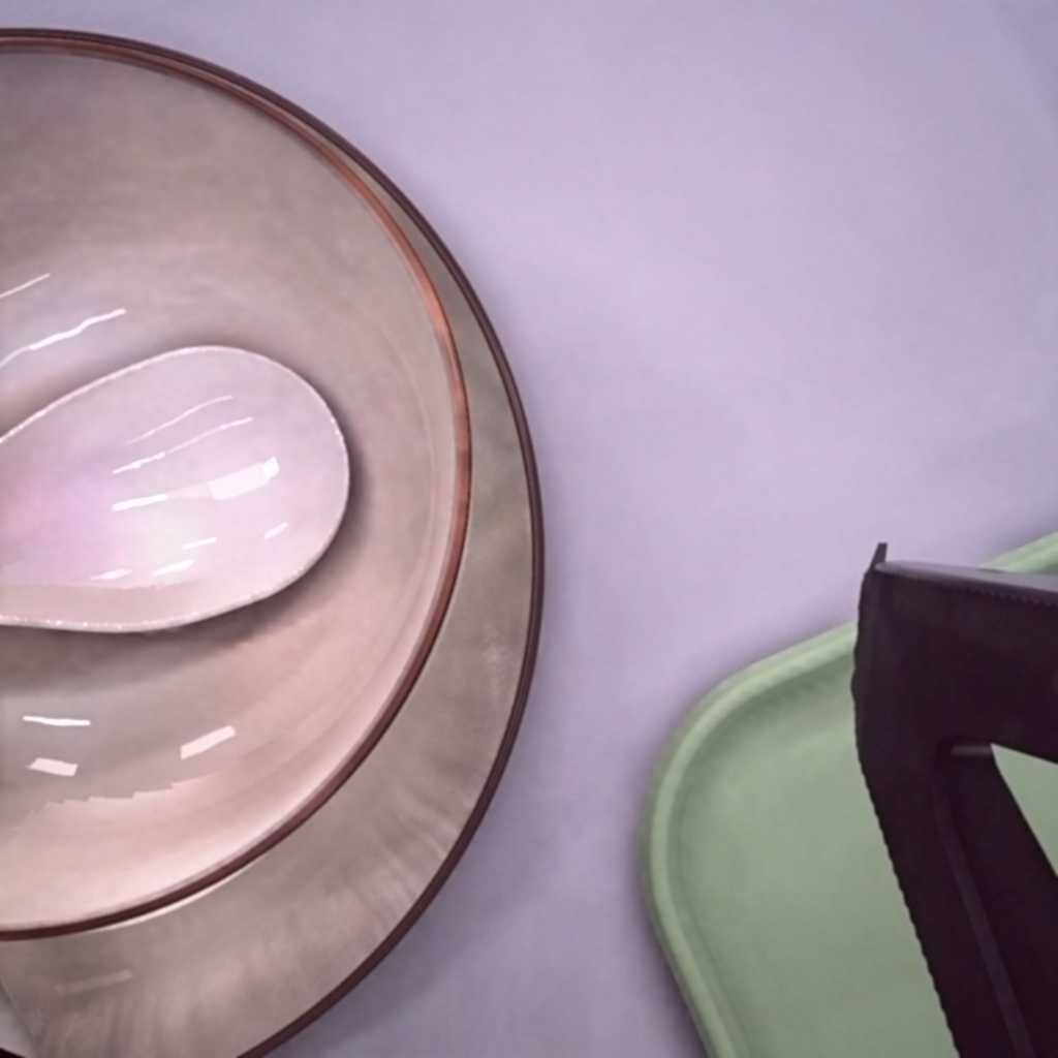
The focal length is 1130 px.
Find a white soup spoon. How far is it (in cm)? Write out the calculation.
Location: (155, 505)
Edges: (174, 350), (174, 625)
Apparent size = 625 − 350 = 275 px
Real size ≈ 4.5 cm
Distance from the camera = focal length × real size ÷ apparent size = 1130 × 4.5 ÷ 275 = 18.5 cm
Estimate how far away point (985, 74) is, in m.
0.219
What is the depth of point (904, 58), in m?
0.221
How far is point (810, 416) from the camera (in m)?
0.213
